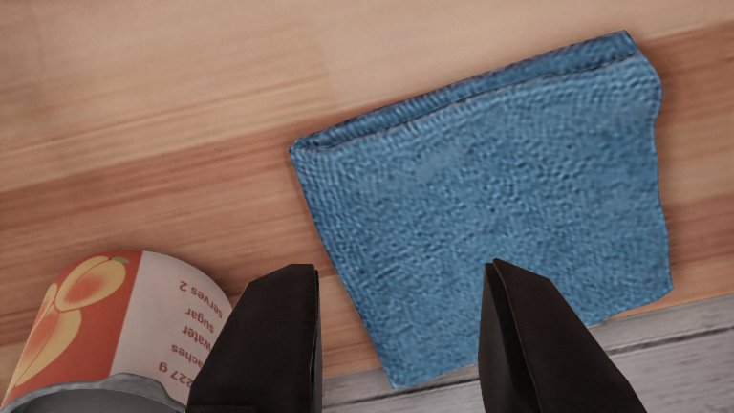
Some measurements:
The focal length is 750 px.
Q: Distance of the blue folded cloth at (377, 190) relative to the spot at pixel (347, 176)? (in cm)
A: Just about 1.0 cm.
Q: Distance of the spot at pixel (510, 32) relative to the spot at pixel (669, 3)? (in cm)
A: Just about 4.3 cm.
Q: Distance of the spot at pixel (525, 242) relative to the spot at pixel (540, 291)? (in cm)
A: Just about 12.1 cm.
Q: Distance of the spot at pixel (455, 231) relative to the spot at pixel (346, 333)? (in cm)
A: Just about 6.3 cm.
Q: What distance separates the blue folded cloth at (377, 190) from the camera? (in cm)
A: It's roughly 22.2 cm from the lens.
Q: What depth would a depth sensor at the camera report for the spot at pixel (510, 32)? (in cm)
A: 20.6 cm from the camera.
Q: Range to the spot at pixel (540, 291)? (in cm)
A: It's 12.2 cm away.
